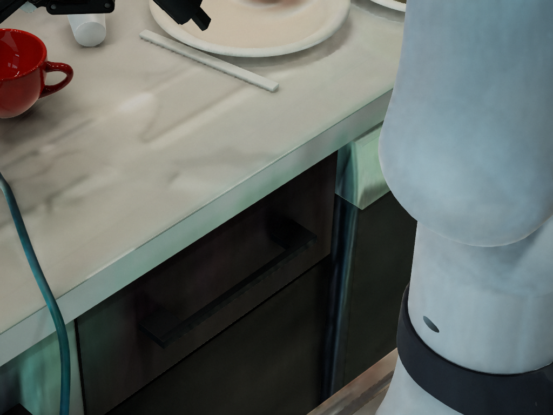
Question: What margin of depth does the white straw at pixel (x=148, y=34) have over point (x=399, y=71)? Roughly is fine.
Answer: approx. 0.8m

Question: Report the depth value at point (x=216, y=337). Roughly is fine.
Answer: approx. 1.4m

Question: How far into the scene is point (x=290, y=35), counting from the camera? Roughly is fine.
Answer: approx. 1.4m

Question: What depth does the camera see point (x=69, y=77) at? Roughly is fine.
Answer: approx. 1.3m

